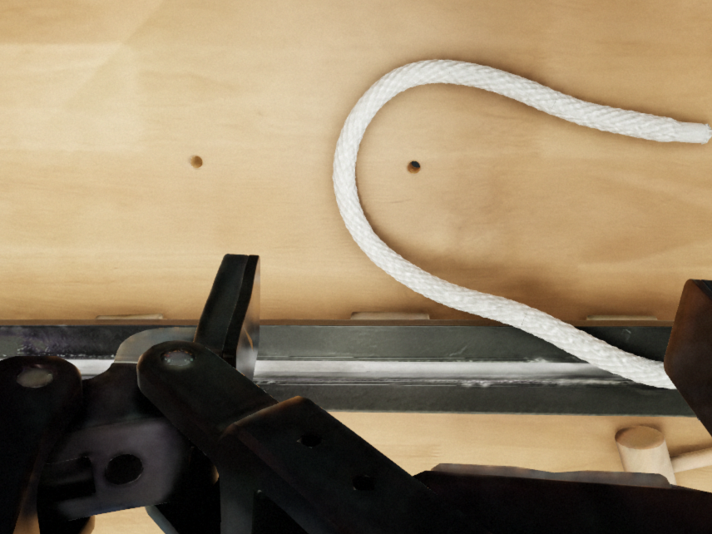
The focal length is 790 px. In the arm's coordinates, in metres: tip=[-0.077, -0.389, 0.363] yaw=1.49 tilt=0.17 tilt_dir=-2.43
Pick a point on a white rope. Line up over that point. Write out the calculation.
White rope: pixel (428, 287)
Going straight down, the gripper lands at: (438, 96)
Error right in the picture ~ 0.006 m
Error up in the picture ~ -0.125 m
Picture right, in the arm's axes = (cos(yaw), sin(yaw)) = (cos(1.49), sin(1.49)) = (0.081, 0.997)
Picture up, in the arm's axes = (-sin(yaw), cos(yaw)) = (-0.997, 0.081)
Move = error right * picture right + error up * picture up = 0.006 * (0.081, 0.997) + (-0.125) * (-0.997, 0.081) = (0.125, -0.004) m
New position = tip + move = (-0.077, -0.389) + (0.125, -0.004) = (0.048, -0.393) m
Distance to move = sqrt(0.125**2 + (-0.004)**2) = 0.125 m
Lined up before the move (within 0.02 m)? 0.125 >= 0.02, so no
